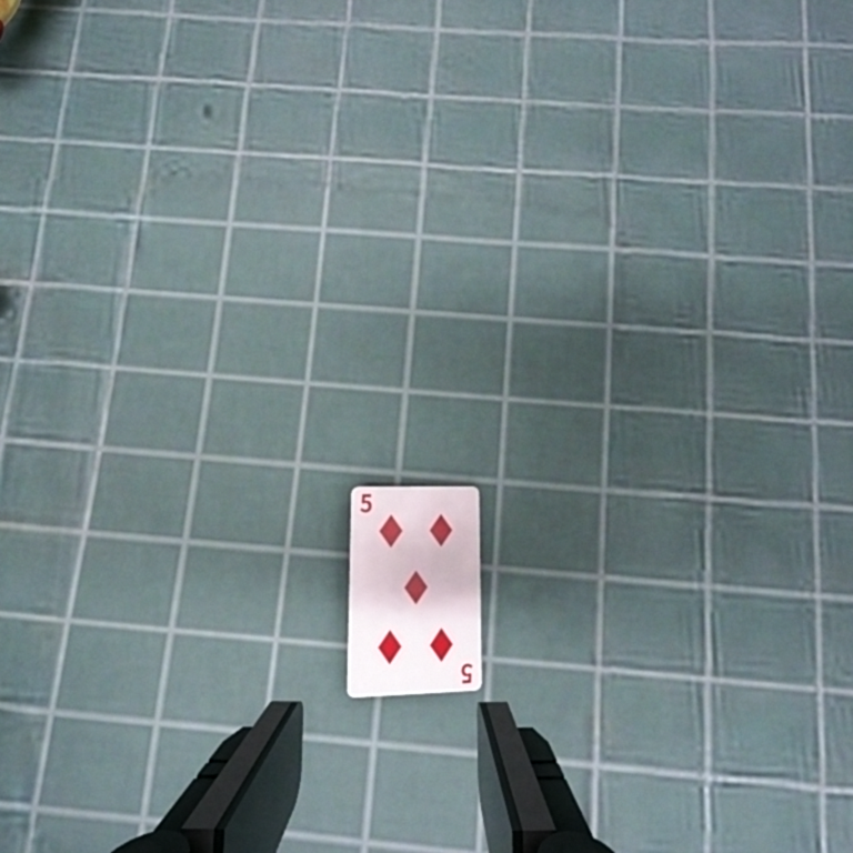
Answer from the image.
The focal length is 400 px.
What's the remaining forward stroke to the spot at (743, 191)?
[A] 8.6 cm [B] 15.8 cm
[A]
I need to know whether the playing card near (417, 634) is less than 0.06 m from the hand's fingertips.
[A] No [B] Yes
[A]
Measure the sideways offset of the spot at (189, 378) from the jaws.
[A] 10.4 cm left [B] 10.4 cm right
[A]
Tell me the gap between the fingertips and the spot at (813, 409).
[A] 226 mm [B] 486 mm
[A]
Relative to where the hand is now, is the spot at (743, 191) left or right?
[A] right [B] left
[A]
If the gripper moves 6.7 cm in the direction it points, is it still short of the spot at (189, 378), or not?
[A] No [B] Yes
[B]
